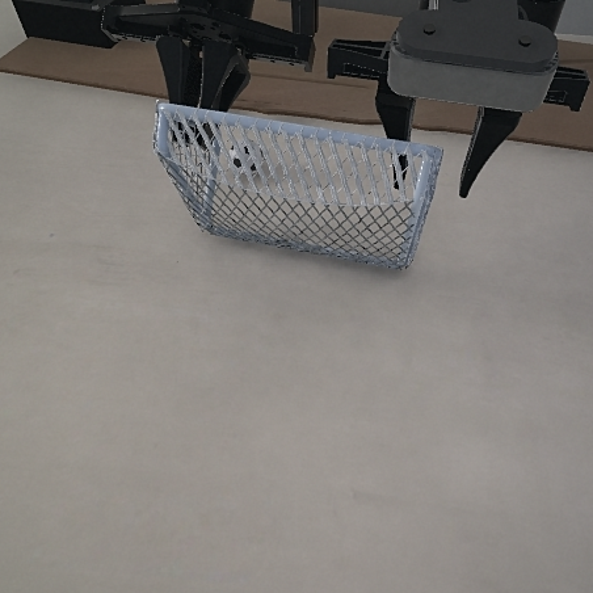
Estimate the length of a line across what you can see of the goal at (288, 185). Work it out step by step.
Physical span: about 18.8 cm
Edges: (162, 165), (428, 209)
Apparent span = sqrt((428 - 162)^2 + (209 - 165)^2) = 270 px
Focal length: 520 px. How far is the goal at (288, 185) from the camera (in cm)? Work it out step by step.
Depth = focal length * physical span / apparent span = 520 * 18.8 / 270 = 36.2 cm
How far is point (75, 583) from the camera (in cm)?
30.3
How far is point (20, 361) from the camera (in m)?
0.395
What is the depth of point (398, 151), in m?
0.330
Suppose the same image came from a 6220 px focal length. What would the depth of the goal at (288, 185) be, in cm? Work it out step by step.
Depth = focal length * physical span / apparent span = 6220 * 18.8 / 270 = 433.1 cm
